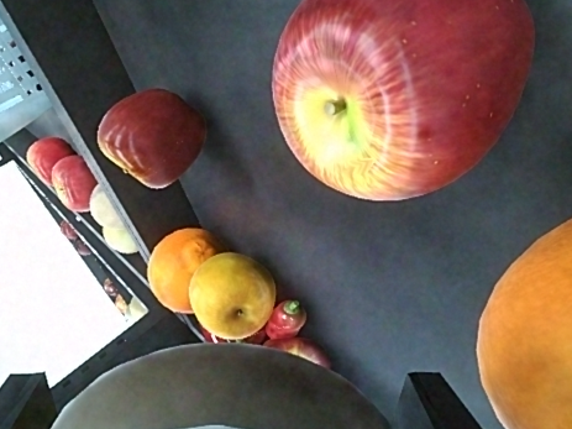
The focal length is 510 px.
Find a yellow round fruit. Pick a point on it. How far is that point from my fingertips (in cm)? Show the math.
Where the fingertips would meet: at (226, 405), depth ≈ 10.0 cm
Yellow round fruit: at (236, 293), depth ≈ 48.0 cm
Ahead = object depth - fingertip depth = 48.0 - 10.0 = 38.0 cm
Right of the fingertips ≈ -0.9 cm
Down from the fingertips ≈ 4.5 cm
Straight-line distance = sqrt(ahead^2 + right^2 + down^2) = sqrt(38.0^2 + (-0.9)^2 + 4.5^2) = 38.3 cm
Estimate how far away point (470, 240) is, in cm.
26.0
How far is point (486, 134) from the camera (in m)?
0.145
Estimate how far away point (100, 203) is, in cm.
73.0
